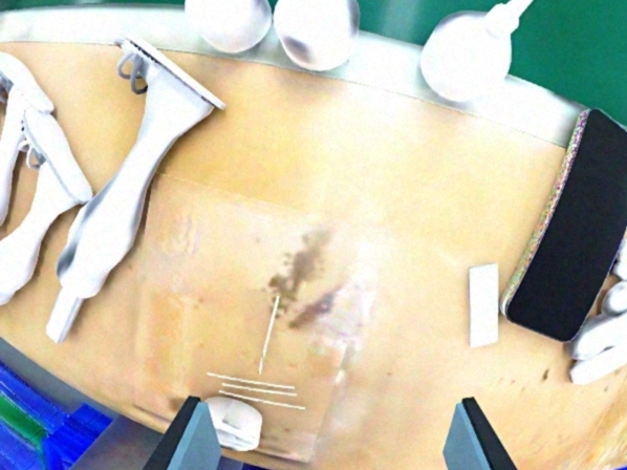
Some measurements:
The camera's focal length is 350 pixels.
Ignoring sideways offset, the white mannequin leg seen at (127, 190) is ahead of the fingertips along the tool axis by 98 millimeters.
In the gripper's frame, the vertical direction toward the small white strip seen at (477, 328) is down.
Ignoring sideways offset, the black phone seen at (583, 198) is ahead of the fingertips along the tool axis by 104 millimeters.
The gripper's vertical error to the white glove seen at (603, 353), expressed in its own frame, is 56 millimeters down.
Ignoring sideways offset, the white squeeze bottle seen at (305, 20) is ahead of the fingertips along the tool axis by 78 millimeters.
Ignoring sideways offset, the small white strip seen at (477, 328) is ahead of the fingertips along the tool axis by 104 millimeters.
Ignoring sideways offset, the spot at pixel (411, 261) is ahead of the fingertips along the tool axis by 115 millimeters.
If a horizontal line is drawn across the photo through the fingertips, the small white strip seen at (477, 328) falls above it.
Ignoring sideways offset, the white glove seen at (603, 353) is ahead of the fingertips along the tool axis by 86 millimeters.
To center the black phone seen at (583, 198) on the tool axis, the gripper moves 166 millimeters to the right and 63 millimeters up.
